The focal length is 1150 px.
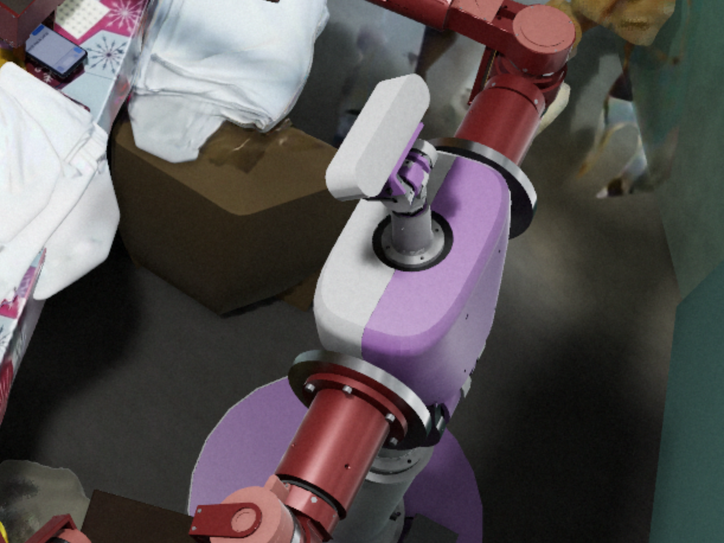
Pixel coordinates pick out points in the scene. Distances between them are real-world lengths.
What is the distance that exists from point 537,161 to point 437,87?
12.63 inches

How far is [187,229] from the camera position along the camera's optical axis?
225.4 centimetres

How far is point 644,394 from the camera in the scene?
2.74 meters

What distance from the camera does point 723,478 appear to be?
2296 millimetres

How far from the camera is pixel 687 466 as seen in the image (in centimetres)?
248.6

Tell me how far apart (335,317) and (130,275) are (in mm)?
1439

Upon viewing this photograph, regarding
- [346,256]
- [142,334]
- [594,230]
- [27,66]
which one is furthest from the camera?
[594,230]

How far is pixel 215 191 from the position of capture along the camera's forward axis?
2.13 m

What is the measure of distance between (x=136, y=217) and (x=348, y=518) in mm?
805

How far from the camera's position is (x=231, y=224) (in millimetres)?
2151

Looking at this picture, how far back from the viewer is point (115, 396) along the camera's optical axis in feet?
8.14

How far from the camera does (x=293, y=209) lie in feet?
7.18

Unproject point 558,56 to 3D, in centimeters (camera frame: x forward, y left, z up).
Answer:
(152.2, -24.7, 27.2)

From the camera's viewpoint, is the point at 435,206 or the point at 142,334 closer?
the point at 435,206

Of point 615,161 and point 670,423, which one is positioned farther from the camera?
point 615,161

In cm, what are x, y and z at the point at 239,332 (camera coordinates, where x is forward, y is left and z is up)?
(261.3, 27.8, -13.9)

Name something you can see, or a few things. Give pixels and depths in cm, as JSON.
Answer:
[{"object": "smartphone", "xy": [56, 45], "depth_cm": 193.9}]

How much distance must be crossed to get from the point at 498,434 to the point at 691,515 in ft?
1.46
